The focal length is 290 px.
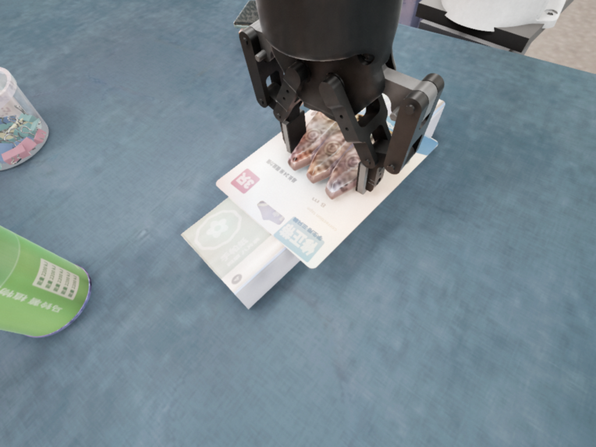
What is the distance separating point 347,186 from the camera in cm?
24.1

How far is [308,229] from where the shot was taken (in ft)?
0.775

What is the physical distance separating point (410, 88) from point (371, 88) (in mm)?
20

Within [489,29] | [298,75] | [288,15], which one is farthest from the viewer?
[489,29]

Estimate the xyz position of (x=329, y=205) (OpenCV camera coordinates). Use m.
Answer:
(0.026, -0.015, 0.246)

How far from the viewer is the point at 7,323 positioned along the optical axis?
0.739 feet

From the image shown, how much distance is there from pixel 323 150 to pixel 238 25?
310 millimetres

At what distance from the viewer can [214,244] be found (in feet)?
0.786

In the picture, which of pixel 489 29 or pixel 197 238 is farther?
pixel 489 29

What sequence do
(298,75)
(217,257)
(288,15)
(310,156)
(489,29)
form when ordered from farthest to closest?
1. (489,29)
2. (310,156)
3. (217,257)
4. (298,75)
5. (288,15)

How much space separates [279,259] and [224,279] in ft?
0.151

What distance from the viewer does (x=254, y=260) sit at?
0.754 feet

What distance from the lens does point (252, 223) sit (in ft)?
0.809

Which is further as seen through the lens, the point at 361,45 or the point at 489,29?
the point at 489,29

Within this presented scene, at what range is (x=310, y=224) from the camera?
23.8 centimetres

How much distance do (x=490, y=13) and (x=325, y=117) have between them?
33.1cm

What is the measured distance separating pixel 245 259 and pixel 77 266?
0.180 meters

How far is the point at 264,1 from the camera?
0.443 ft

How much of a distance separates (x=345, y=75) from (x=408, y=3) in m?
0.573

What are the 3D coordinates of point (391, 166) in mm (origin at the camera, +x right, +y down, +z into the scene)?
(61, -38, 193)

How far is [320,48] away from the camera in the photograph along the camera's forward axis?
139mm

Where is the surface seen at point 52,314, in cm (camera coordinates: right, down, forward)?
(-20.6, 7.6, 24.7)

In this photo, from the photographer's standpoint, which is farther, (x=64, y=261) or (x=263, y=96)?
(x=64, y=261)
